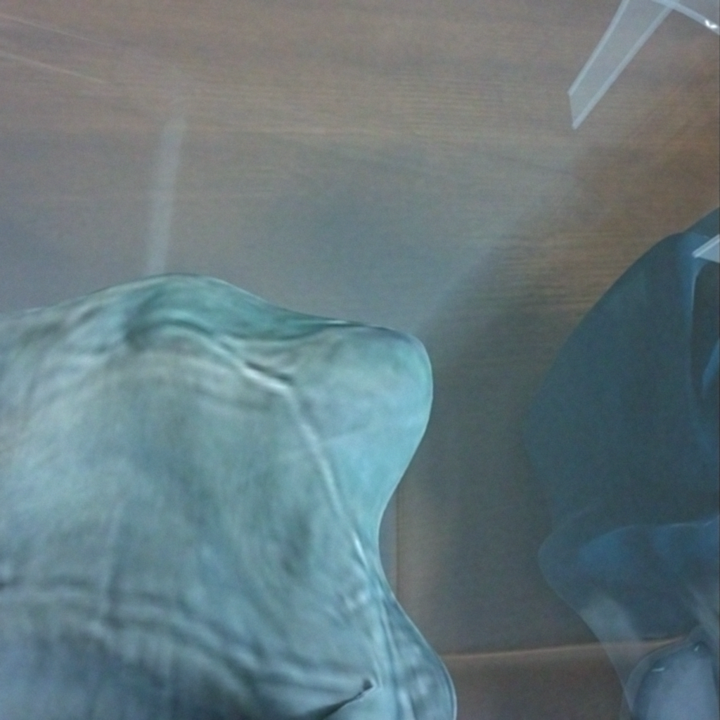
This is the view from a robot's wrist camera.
### Need depth of the spot at pixel [79, 644] from the camera. Use cm. Just the number.
10.4

### Depth to the spot at pixel [293, 545], please. Use cm. Just the number.
10.6

### For this image, determine the depth of the spot at pixel [285, 552]. Use cm. Just the number.
10.6

### Looking at this photo, what's the depth of the spot at pixel [193, 478]? Use cm. Just the number.
11.2

### Quick one: depth of the spot at pixel [152, 512]? Use cm. Just the number.
11.3

### What's the distance from my viewpoint to the spot at pixel [303, 477]? Use cm. Just the number.
10.8

### Please tell me the depth of the spot at pixel [298, 678] as seen from the camera. Use cm. Just the number.
9.9

